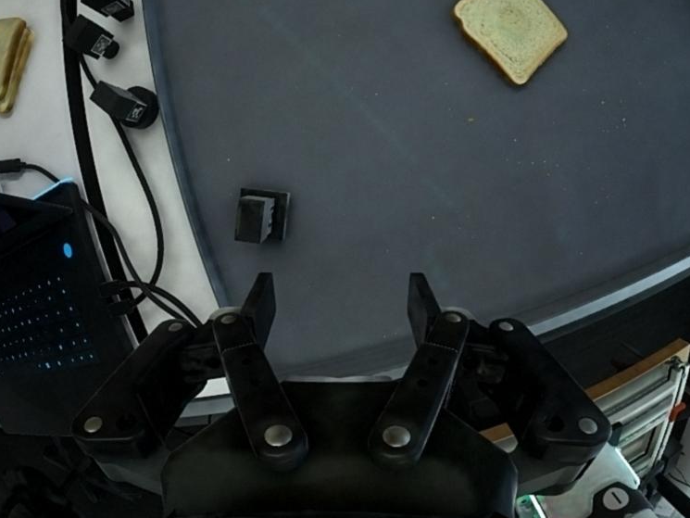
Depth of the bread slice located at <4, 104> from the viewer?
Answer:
0.248 meters.
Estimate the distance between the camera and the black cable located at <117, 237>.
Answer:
0.291 meters.
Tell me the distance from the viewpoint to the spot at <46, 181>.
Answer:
0.285 meters.
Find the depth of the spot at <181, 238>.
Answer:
0.317 meters.
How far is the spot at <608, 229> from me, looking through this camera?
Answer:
0.322 meters.
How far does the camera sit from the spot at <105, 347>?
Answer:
0.308 meters.
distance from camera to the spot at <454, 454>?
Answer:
0.068 meters.
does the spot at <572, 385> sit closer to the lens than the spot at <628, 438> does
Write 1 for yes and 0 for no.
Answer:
1
